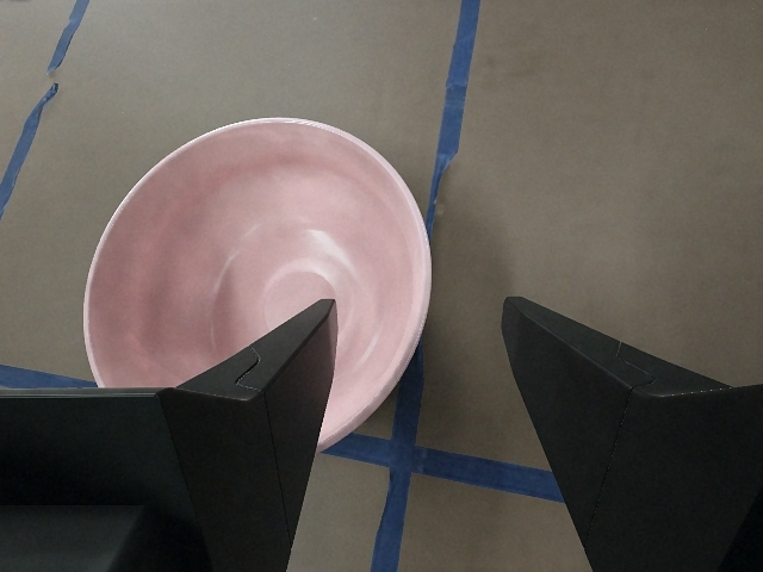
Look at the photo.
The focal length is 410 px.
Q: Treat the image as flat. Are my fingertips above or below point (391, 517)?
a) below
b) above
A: b) above
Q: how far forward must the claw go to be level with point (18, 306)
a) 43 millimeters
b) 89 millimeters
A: b) 89 millimeters
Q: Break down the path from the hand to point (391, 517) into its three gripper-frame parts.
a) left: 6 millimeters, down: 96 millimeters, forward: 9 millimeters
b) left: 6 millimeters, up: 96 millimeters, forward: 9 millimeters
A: a) left: 6 millimeters, down: 96 millimeters, forward: 9 millimeters
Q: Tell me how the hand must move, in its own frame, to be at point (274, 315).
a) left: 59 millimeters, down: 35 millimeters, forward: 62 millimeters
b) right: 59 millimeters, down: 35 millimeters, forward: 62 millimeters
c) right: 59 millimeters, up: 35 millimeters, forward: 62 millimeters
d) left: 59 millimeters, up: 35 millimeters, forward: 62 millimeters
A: a) left: 59 millimeters, down: 35 millimeters, forward: 62 millimeters
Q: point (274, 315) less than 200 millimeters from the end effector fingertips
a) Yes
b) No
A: a) Yes
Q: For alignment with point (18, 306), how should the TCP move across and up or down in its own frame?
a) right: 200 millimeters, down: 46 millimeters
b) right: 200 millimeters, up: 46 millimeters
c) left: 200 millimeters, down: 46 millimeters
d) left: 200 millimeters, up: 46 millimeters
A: c) left: 200 millimeters, down: 46 millimeters
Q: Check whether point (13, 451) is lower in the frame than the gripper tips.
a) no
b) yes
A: b) yes
